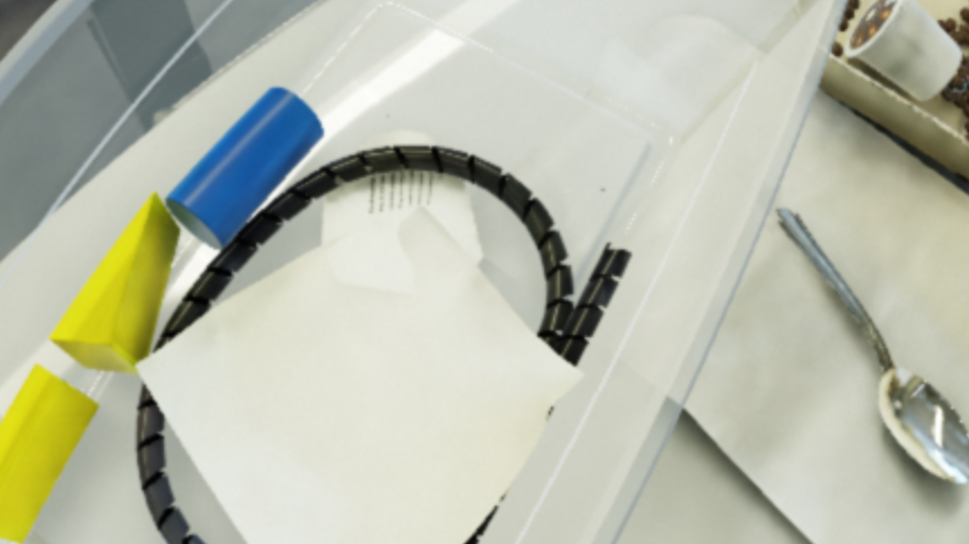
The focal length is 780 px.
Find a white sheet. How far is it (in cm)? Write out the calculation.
Position in the image: (430, 405)
Opposite edges: (227, 514), (507, 304)
Apparent span = sqrt((507 - 227)**2 + (514 - 304)**2) = 350 px
True span ~ 12.2 cm
Depth = focal length * true span / apparent span = 780 * 12.2 / 350 = 27.2 cm
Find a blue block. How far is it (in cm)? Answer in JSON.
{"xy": [288, 138], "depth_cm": 26.8}
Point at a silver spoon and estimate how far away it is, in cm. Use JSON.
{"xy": [940, 439], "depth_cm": 28.8}
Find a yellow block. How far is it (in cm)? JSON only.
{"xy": [118, 297], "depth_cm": 24.1}
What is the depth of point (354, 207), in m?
0.288
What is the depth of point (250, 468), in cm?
25.6
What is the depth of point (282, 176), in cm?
27.4
